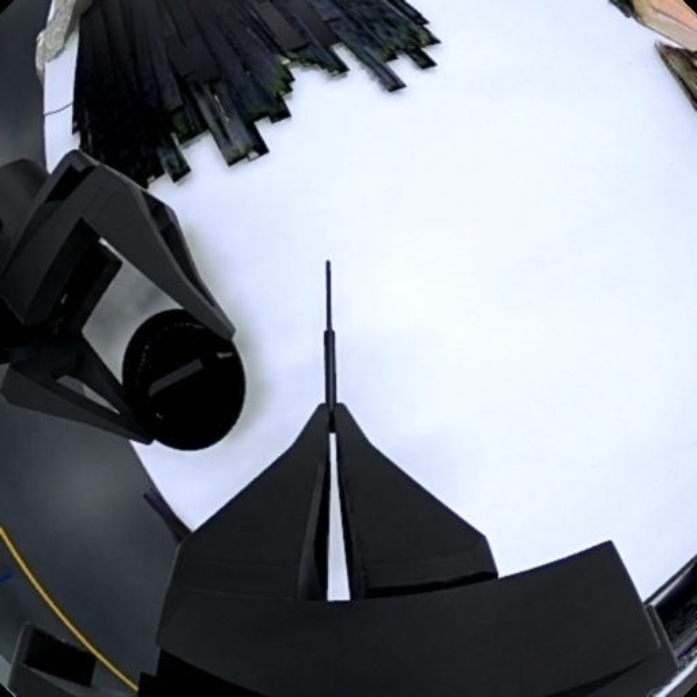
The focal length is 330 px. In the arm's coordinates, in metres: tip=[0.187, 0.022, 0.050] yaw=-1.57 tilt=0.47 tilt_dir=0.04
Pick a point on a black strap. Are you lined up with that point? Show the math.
Black strap: pixel (290, 40)
Going straight down, the gripper lands at: (334, 386)
Error right in the picture ≈ -0.028 m
Error up in the picture ≈ 0.236 m
Picture right, in the arm's axes = (cos(yaw), sin(yaw)) = (cos(-1.57), sin(-1.57)) = (0.001, -1.000)
Picture up, in the arm's axes = (-sin(yaw), cos(yaw)) = (1.000, 0.001)
Move = error right · picture right + error up · picture up = -0.028 · (0.001, -1.000) + 0.236 · (1.000, 0.001) = (0.236, 0.028) m
Goal = tip + move = (0.187, 0.022) + (0.236, 0.028) = (0.423, 0.050) m
Length of the move = √(0.236² + 0.028²) = 0.238 m
Lined up (within 0.02 m)? 0.238 ≥ 0.02, so no
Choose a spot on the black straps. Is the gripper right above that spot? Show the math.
Black straps: pixel (187, 26)
Going straight down, the gripper lands at: (334, 386)
Error right in the picture ≈ -0.118 m
Error up in the picture ≈ 0.286 m
Picture right, in the arm's axes = (cos(yaw), sin(yaw)) = (cos(-1.57), sin(-1.57)) = (0.001, -1.000)
Picture up, in the arm's axes = (-sin(yaw), cos(yaw)) = (1.000, 0.001)
Move = error right · picture right + error up · picture up = -0.118 · (0.001, -1.000) + 0.286 · (1.000, 0.001) = (0.286, 0.118) m
Goal = tip + move = (0.187, 0.022) + (0.286, 0.118) = (0.473, 0.140) m
Length of the move = √(0.286² + 0.118²) = 0.309 m
Lined up (within 0.02 m)? 0.309 ≥ 0.02, so no
